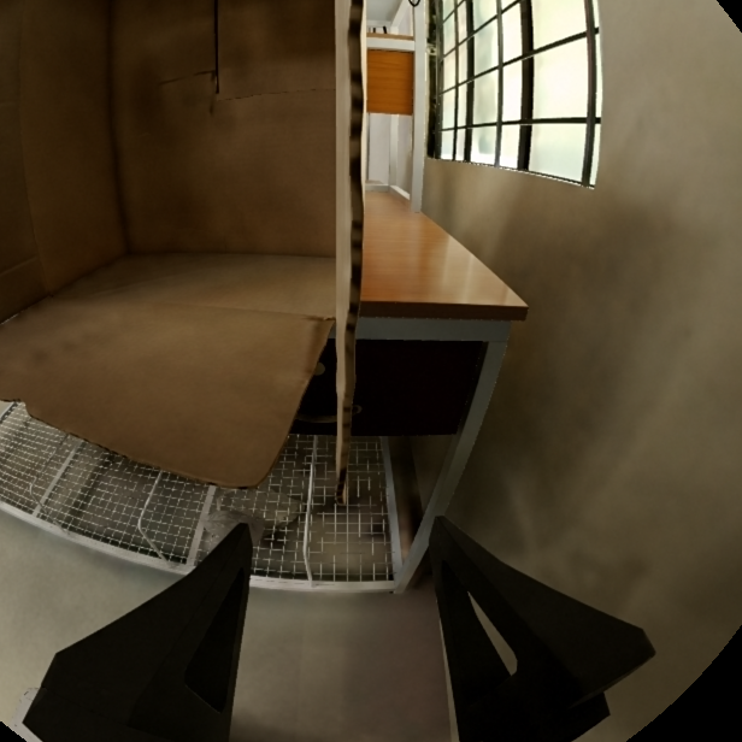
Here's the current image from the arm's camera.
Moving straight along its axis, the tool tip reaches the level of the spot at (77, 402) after 8.2 cm.
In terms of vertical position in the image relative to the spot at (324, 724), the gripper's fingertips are further up.
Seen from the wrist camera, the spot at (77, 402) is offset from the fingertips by 16.1 cm left.
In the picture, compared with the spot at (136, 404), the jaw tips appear lower.
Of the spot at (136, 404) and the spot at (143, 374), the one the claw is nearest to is the spot at (136, 404).
